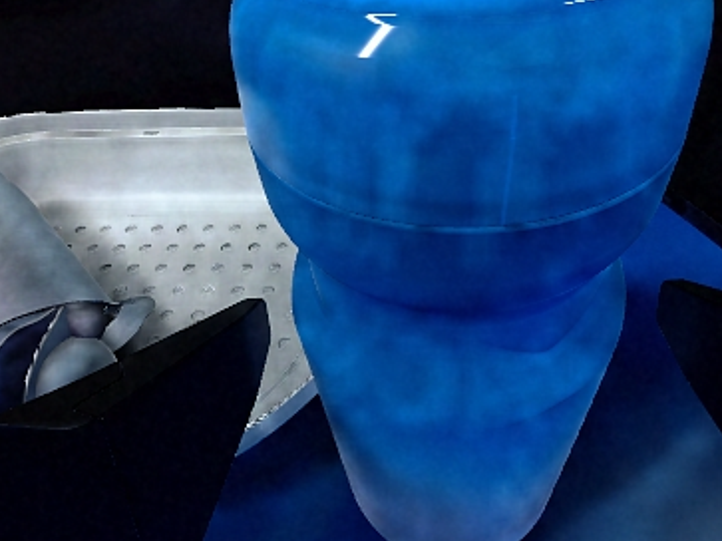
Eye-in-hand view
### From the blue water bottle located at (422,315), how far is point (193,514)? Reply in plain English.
The estimated distance from point (193,514) to the blue water bottle located at (422,315) is 4.8 centimeters.

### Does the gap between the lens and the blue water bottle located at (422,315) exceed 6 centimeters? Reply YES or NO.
YES

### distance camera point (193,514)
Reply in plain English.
The estimated depth of point (193,514) from the camera is 8.4 centimeters.

